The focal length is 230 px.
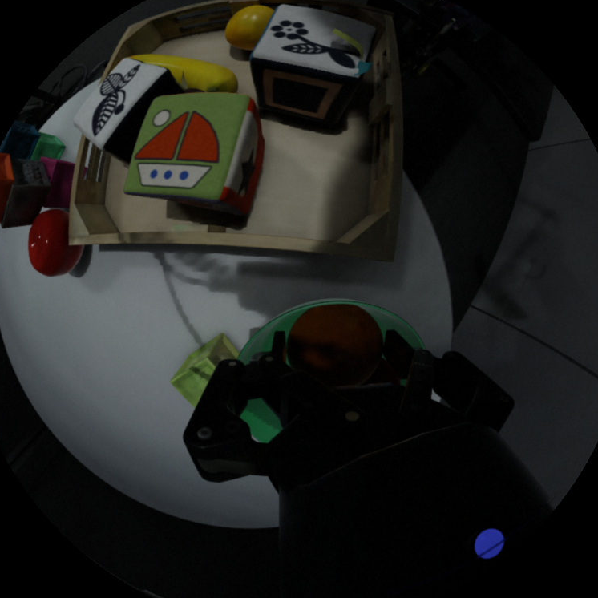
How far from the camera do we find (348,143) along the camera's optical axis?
0.576ft

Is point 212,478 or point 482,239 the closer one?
point 212,478

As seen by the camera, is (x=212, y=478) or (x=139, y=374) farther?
(x=139, y=374)

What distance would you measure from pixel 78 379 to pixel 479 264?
1.557 metres

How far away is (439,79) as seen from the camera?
0.667m

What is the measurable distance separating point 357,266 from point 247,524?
2.178 feet

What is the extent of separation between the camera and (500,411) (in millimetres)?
65

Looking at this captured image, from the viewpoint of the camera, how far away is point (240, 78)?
150mm

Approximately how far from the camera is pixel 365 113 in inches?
6.54

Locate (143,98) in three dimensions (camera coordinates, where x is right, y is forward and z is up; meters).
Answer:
(-0.112, 0.092, 0.143)

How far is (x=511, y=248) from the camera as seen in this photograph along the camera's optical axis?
0.835 meters

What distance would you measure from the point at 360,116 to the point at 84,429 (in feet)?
2.315

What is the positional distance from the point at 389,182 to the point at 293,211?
86mm

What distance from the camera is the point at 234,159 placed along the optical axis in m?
0.112

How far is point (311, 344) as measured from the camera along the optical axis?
0.471 ft

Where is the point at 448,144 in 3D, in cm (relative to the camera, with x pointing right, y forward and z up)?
(74.5, 78.8, 76.4)

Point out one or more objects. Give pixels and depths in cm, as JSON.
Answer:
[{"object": "patterned block", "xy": [288, 77], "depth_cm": 10.5}, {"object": "round red fruit", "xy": [58, 262], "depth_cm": 14.3}]

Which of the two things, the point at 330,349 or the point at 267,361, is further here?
the point at 330,349
